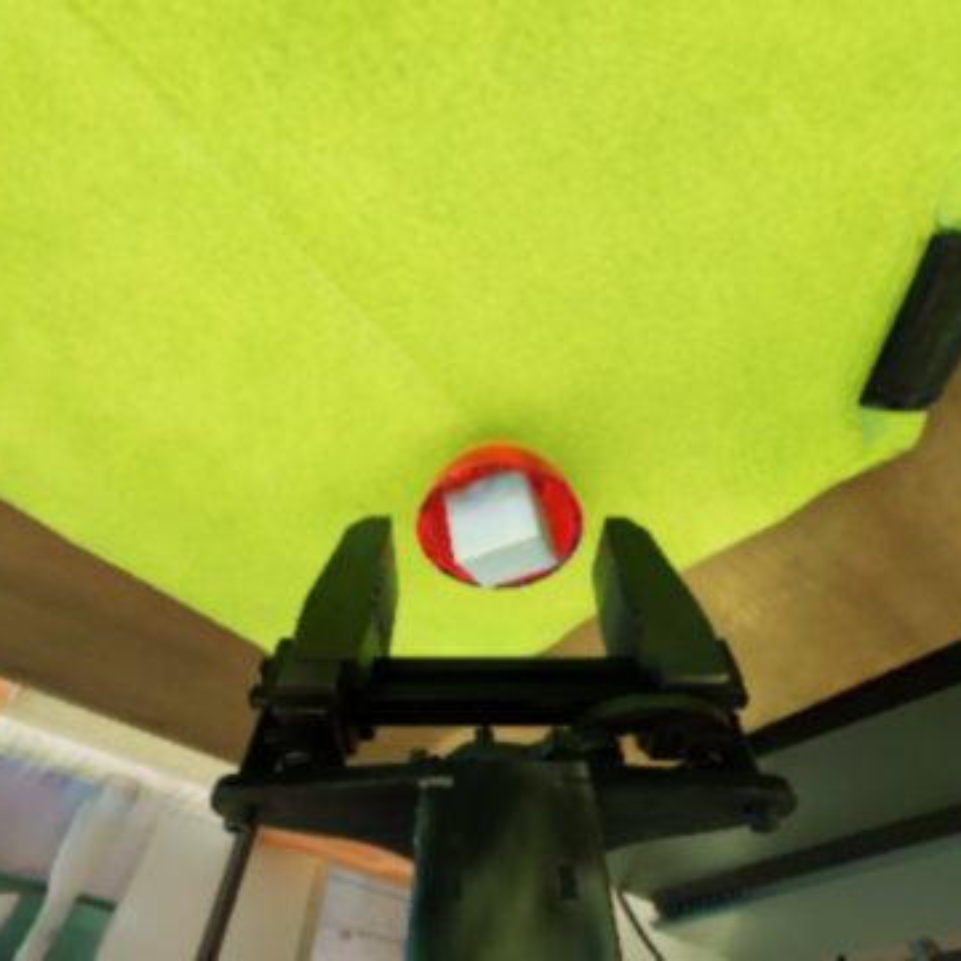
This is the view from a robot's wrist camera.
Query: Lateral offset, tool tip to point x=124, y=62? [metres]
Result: left: 0.079 metres
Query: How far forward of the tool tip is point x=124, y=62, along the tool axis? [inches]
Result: approximately 1.4 inches
